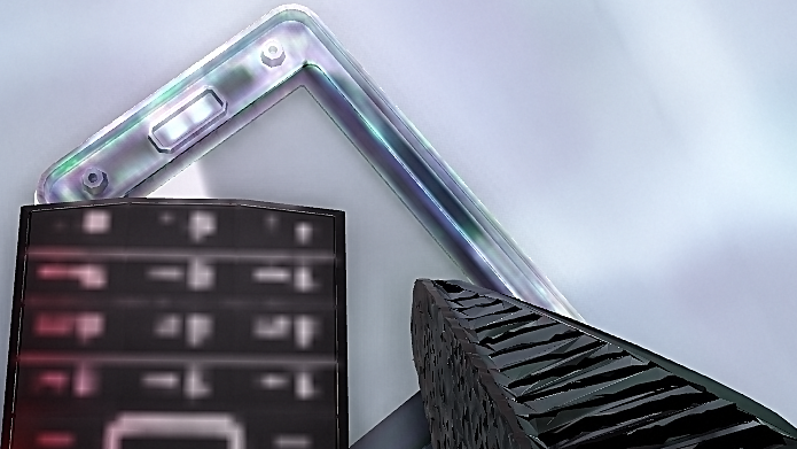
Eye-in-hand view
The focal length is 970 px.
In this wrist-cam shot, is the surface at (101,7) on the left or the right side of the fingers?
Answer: left
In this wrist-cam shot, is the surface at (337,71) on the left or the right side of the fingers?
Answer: right
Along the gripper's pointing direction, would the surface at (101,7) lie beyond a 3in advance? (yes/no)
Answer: no
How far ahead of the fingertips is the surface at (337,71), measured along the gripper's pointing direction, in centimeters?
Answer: 3.3cm
